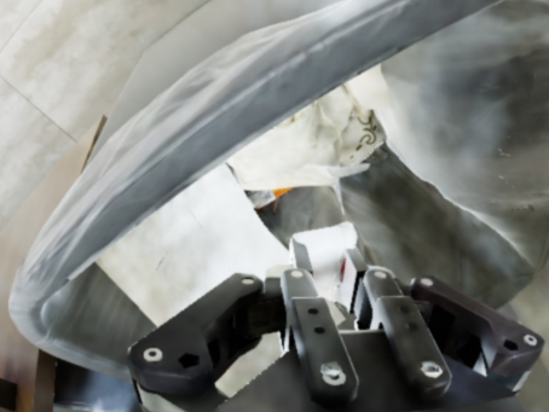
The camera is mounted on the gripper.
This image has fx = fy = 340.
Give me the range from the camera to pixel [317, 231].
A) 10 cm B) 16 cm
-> B)
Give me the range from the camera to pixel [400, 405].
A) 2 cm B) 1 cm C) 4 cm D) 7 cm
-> D)
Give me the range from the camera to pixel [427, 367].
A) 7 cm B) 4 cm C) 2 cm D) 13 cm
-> A)
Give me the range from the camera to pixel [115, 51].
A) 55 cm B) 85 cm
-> A)
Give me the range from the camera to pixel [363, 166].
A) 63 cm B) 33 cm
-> B)
